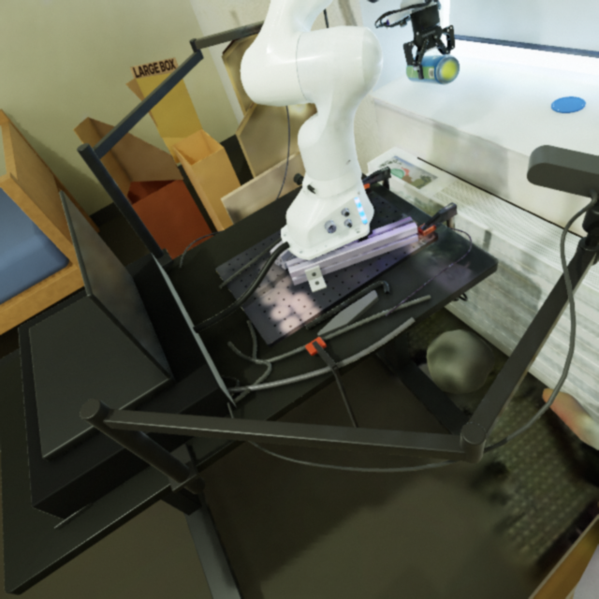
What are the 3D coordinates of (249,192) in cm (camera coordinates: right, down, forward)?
(-20.5, -43.9, 173.1)

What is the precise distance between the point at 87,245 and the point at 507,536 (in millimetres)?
1302

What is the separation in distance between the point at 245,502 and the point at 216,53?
2450mm

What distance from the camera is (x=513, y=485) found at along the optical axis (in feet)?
4.149

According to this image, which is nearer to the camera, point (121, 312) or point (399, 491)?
point (121, 312)

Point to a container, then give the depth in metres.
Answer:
(442, 71), 1.147 metres

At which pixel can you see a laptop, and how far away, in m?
(109, 365), 0.817 m

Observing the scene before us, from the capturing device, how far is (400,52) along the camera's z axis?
4.521 ft

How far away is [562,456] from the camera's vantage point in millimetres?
1278

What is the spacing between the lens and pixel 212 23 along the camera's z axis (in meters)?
2.315

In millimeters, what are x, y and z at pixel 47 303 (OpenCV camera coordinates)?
(-1175, 20, 1969)

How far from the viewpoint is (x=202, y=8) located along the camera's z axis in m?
2.322

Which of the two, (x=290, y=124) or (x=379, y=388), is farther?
(x=290, y=124)

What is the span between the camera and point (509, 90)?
1.197 m

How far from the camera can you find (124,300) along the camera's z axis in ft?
2.507

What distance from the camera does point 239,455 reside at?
5.114 ft

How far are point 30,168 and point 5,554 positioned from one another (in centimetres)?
185.5

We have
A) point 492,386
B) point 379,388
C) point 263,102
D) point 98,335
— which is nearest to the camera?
point 492,386

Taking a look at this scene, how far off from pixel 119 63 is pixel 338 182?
2.225 meters
